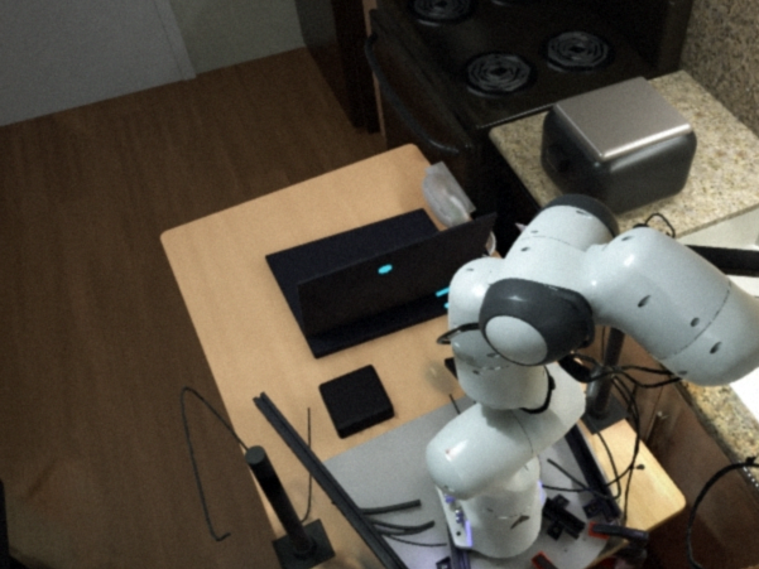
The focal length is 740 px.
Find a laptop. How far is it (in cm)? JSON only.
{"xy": [409, 278], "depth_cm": 152.9}
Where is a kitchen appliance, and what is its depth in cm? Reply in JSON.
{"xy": [634, 126], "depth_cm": 159.0}
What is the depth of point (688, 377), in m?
0.745
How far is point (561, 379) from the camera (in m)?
1.038
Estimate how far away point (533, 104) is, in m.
1.965
